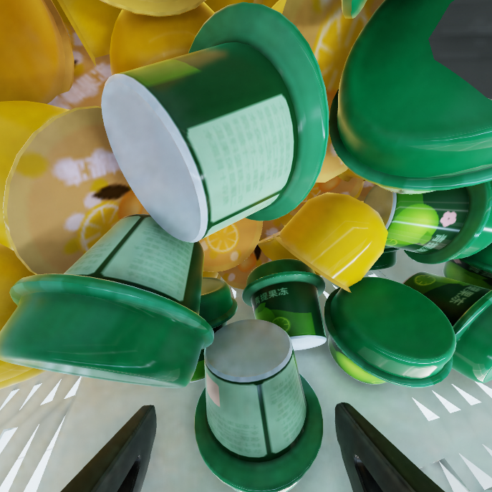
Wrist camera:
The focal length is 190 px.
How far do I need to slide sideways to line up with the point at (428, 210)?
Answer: 9.9cm right
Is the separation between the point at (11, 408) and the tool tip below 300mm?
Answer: yes
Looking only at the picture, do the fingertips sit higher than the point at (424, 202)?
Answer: no
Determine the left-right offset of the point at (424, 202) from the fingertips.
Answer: 9.7cm right
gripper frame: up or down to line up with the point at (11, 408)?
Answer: down
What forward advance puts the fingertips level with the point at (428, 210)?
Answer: 4.2cm
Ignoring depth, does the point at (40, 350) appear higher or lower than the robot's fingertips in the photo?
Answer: higher
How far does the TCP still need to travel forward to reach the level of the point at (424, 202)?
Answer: 4.3cm
